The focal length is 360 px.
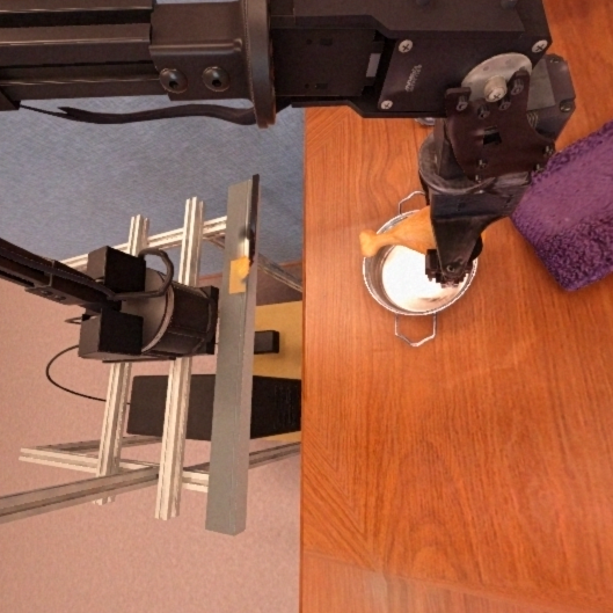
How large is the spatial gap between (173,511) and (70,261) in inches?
19.71

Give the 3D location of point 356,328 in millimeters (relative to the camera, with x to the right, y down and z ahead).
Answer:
(52, 22, 369)

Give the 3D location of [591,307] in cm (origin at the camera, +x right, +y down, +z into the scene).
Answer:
(22.2, 0.1, 28.1)

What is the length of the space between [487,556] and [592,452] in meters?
0.112

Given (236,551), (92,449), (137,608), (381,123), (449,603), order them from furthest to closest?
(137,608), (236,551), (92,449), (381,123), (449,603)

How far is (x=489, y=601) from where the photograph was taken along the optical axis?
27.2 centimetres

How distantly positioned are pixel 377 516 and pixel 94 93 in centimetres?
35.5

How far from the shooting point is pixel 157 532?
4.023ft

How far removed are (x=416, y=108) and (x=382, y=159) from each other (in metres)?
0.286

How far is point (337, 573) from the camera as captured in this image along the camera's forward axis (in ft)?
1.074

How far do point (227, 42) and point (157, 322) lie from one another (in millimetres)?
307

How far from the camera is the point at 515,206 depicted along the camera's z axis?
0.657 feet

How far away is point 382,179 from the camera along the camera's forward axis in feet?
1.285

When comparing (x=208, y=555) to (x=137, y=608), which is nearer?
(x=208, y=555)

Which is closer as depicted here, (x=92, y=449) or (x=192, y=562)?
(x=92, y=449)

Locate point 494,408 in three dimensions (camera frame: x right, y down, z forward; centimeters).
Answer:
(15.5, 8.4, 29.7)

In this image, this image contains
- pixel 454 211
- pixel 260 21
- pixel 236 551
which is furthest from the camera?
pixel 236 551

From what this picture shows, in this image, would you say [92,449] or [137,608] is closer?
[92,449]

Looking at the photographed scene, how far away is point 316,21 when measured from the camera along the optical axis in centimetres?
10.1

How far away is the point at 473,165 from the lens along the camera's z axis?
0.154m

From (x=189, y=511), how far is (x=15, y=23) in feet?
4.408

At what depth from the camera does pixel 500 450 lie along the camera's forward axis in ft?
0.949

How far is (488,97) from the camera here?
11.9 centimetres
